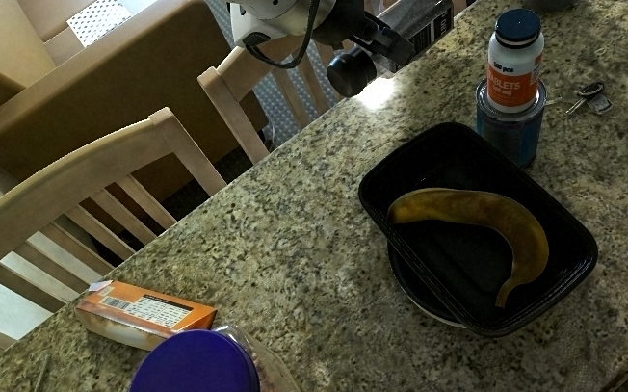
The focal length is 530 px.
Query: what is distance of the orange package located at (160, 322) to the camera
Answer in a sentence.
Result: Seen from the camera, the orange package located at (160, 322) lies at a depth of 64.0 centimetres.
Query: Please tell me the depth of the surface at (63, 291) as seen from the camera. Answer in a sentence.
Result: The distance between the lens and the surface at (63, 291) is 137.7 centimetres.
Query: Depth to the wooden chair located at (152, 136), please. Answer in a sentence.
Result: The camera depth at the wooden chair located at (152, 136) is 76.8 centimetres.
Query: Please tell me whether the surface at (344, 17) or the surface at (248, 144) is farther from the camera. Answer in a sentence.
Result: Of the surface at (344, 17) and the surface at (248, 144), the one farther from the camera is the surface at (248, 144).
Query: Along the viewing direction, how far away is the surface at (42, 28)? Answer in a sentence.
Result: Along the camera's viewing axis, the surface at (42, 28) is 196.2 centimetres out.
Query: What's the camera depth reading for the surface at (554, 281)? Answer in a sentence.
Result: The z-distance from the camera to the surface at (554, 281) is 51.6 centimetres.
